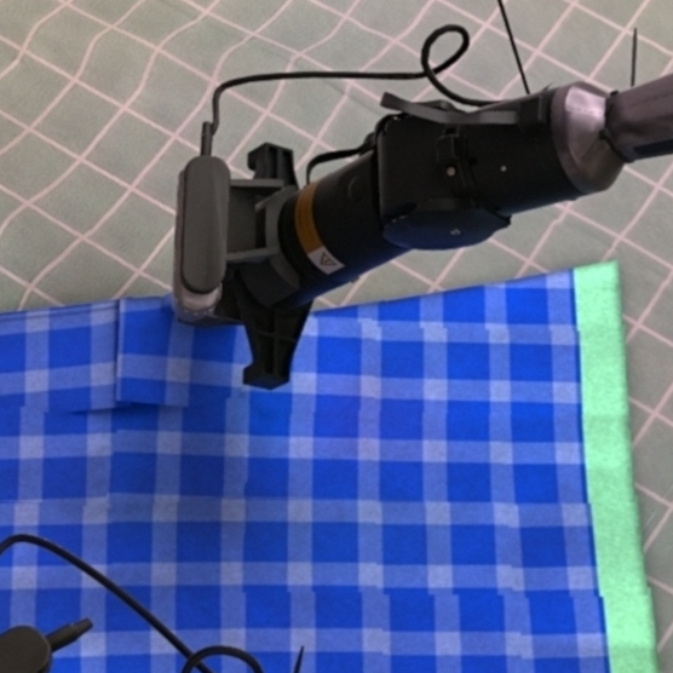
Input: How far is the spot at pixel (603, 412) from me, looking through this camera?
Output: around 1.42 meters
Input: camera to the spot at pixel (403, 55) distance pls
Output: around 1.55 meters
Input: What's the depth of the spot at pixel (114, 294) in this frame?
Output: around 1.45 meters
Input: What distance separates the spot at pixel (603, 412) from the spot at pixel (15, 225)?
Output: around 0.38 meters
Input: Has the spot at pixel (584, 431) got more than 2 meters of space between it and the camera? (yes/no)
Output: no
